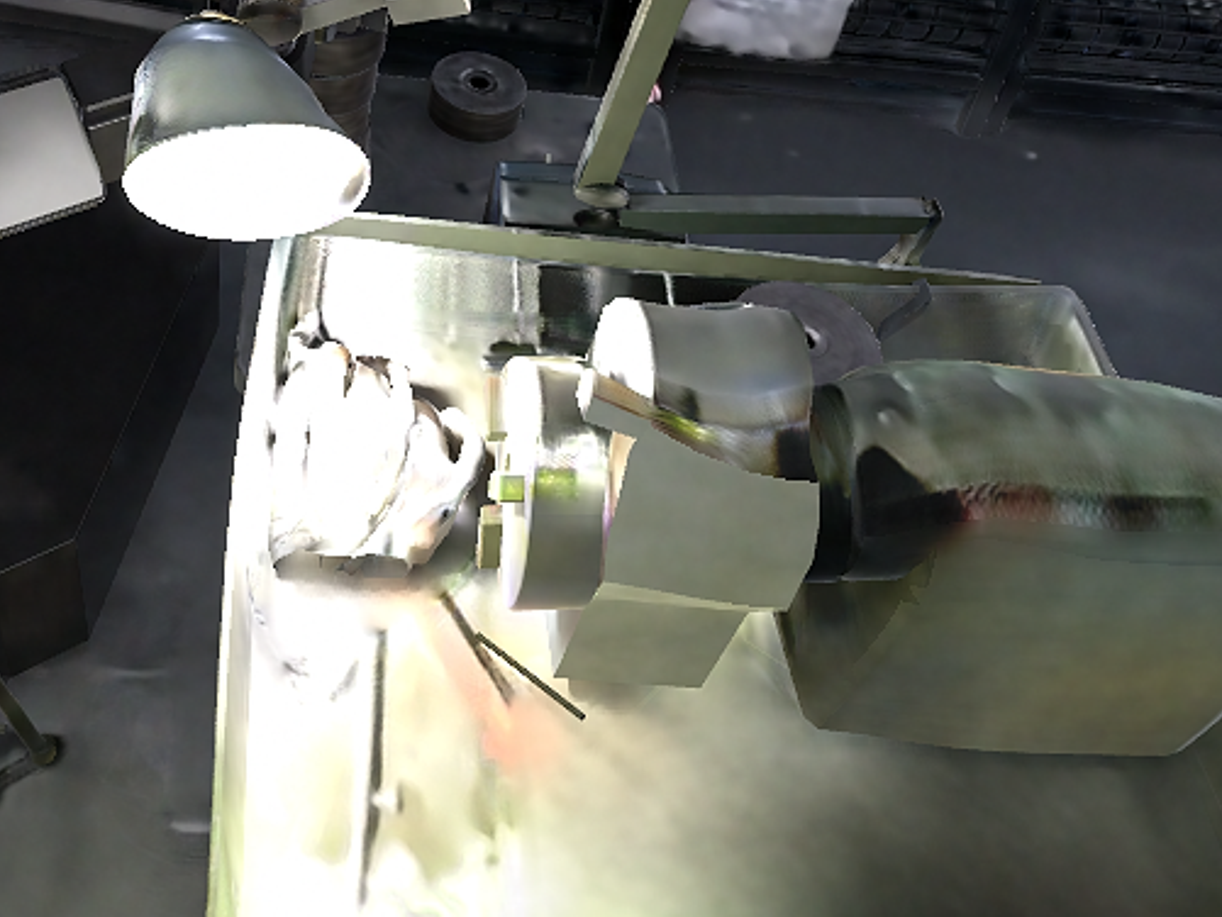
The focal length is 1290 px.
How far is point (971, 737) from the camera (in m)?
0.684
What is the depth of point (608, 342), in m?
0.664
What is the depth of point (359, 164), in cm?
65.1
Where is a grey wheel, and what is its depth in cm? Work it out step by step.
Pixel: (493, 91)
Opposite edges: (429, 88), (524, 107)
Size in the image = √((524 − 429)² + (107 − 88)²) = 97 px
True size ≈ 9.7 cm
Depth = focal length × true size / size in the image = 1290 × 9.7 / 97 = 129.0 cm
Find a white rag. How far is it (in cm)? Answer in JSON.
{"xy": [345, 525], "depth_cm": 70.6}
